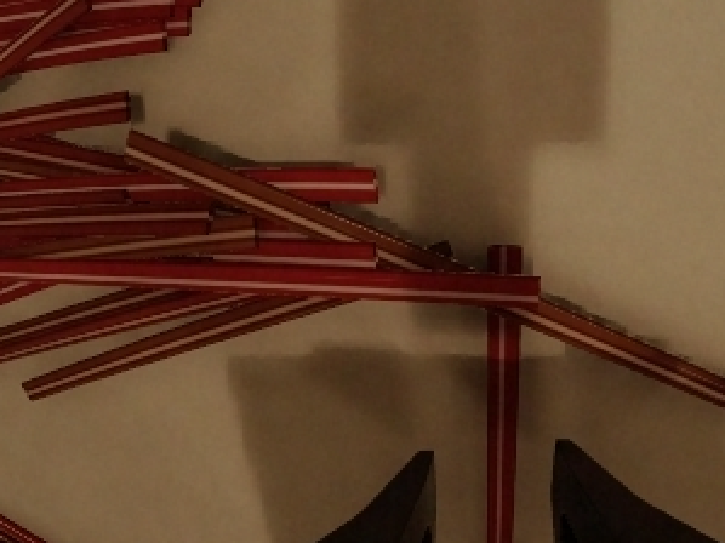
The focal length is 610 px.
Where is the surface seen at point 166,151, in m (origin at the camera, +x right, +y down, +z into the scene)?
(-0.034, -0.020, 0.099)

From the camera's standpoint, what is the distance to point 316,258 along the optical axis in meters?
0.102

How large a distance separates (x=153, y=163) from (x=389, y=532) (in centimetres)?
7.0

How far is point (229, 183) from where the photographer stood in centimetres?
9.9

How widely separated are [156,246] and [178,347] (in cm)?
3.0

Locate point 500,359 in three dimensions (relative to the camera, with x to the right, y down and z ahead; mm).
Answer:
(26, 17, 111)

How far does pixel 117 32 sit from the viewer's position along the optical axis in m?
0.106

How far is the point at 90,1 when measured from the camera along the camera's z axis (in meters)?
0.105

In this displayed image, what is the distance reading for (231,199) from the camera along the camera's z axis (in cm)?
10.1

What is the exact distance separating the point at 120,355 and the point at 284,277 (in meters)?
0.059

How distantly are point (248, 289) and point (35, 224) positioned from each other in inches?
2.16

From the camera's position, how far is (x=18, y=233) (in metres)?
0.121

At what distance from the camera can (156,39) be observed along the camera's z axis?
10.5cm

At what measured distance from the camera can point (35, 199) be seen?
0.389 ft

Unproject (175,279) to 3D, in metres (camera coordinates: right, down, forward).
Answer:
(-0.035, 0.001, 0.110)

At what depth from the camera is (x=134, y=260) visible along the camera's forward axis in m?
0.111
